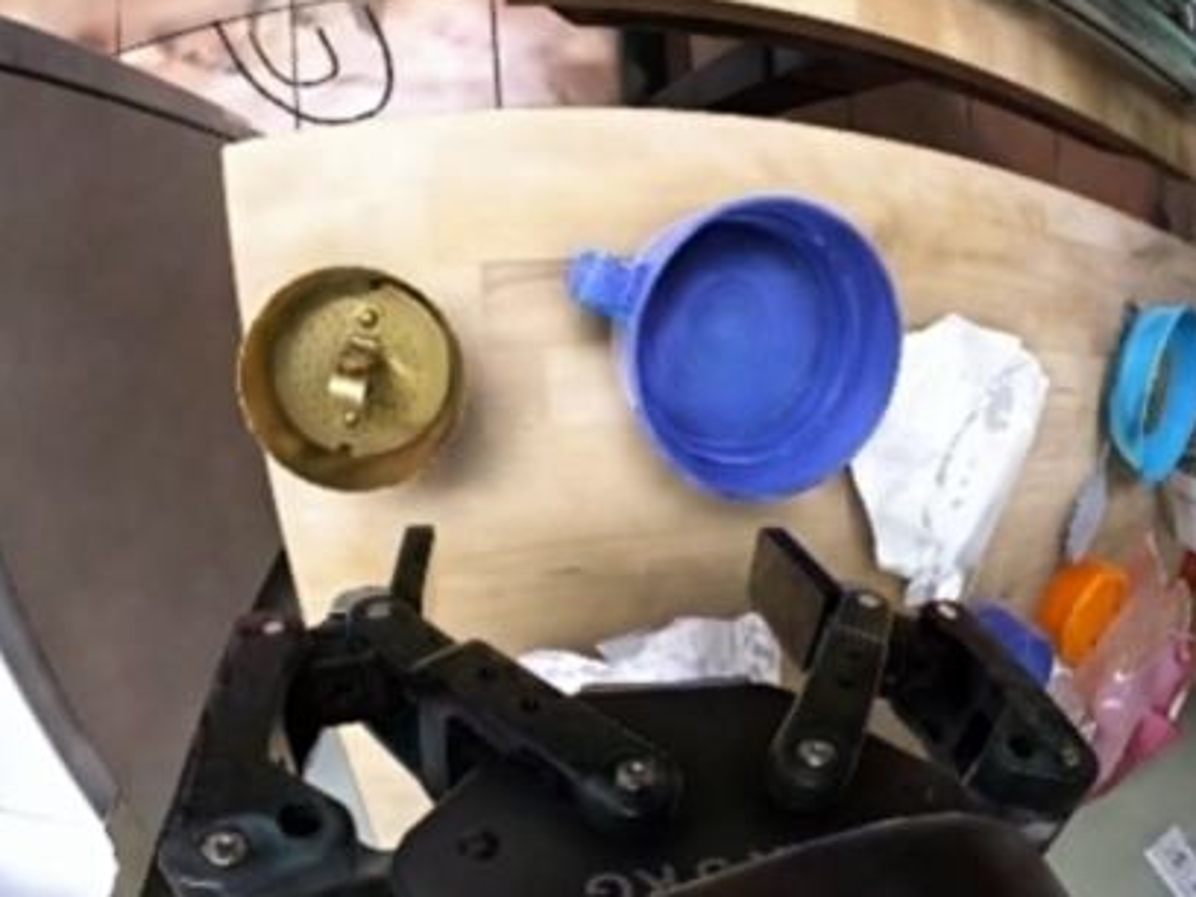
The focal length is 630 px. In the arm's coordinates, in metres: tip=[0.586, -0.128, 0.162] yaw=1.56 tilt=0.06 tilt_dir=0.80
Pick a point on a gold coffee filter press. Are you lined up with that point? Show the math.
Gold coffee filter press: at (370, 341)
Where the gripper would land: (548, 436)
Gap right in the picture ≈ -0.065 m
Gap up in the picture ≈ 0.046 m
Picture right, in the arm's axes = (cos(yaw), sin(yaw)) = (cos(1.56), sin(1.56)) = (0.011, 1.000)
Picture up, in the arm's axes = (-sin(yaw), cos(yaw)) = (-1.000, 0.011)
Move = gap right × picture right + gap up × picture up = -0.065 × (0.011, 1.000) + 0.046 × (-1.000, 0.011) = (-0.047, -0.064) m
Goal = tip + move = (0.586, -0.128) + (-0.047, -0.064) = (0.539, -0.192) m
Distance to move = √((-0.047)² + (-0.064)²) = 0.079 m
Lined up (within 0.02 m)? 0.079 ≥ 0.02, so no
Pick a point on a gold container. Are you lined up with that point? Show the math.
Gold container: at (265, 403)
Where the gripper would land: (548, 436)
Gap right in the picture ≈ -0.099 m
Gap up in the picture ≈ 0.028 m
Picture right, in the arm's axes = (cos(yaw), sin(yaw)) = (cos(1.56), sin(1.56)) = (0.011, 1.000)
Picture up, in the arm's axes = (-sin(yaw), cos(yaw)) = (-1.000, 0.011)
Move = gap right × picture right + gap up × picture up = -0.099 × (0.011, 1.000) + 0.028 × (-1.000, 0.011) = (-0.029, -0.099) m
Goal = tip + move = (0.586, -0.128) + (-0.029, -0.099) = (0.557, -0.227) m
Distance to move = √((-0.029)² + (-0.099)²) = 0.103 m
Lined up (within 0.02 m)? 0.103 ≥ 0.02, so no
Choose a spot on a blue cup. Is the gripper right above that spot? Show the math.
Blue cup: at (801, 309)
Where the gripper would land: (548, 436)
Gap right in the picture ≈ 0.104 m
Gap up in the picture ≈ 0.061 m
Picture right, in the arm's axes = (cos(yaw), sin(yaw)) = (cos(1.56), sin(1.56)) = (0.011, 1.000)
Picture up, in the arm's axes = (-sin(yaw), cos(yaw)) = (-1.000, 0.011)
Move = gap right × picture right + gap up × picture up = 0.104 × (0.011, 1.000) + 0.061 × (-1.000, 0.011) = (-0.060, 0.105) m
Goal = tip + move = (0.586, -0.128) + (-0.060, 0.105) = (0.526, -0.023) m
Distance to move = √((-0.060)² + 0.105²) = 0.121 m
Lined up (within 0.02 m)? 0.121 ≥ 0.02, so no
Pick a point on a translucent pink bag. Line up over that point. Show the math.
Translucent pink bag: at (1132, 646)
Where the gripper would land: (548, 436)
Gap right in the picture ≈ 0.405 m
Gap up in the picture ≈ -0.102 m
Picture right, in the arm's axes = (cos(yaw), sin(yaw)) = (cos(1.56), sin(1.56)) = (0.011, 1.000)
Picture up, in the arm's axes = (-sin(yaw), cos(yaw)) = (-1.000, 0.011)
Move = gap right × picture right + gap up × picture up = 0.405 × (0.011, 1.000) + (-0.102) × (-1.000, 0.011) = (0.106, 0.404) m
Goal = tip + move = (0.586, -0.128) + (0.106, 0.404) = (0.692, 0.276) m
Distance to move = √(0.106² + 0.404²) = 0.418 m
Lined up to begin with (within 0.02 m)? 0.418 ≥ 0.02, so no
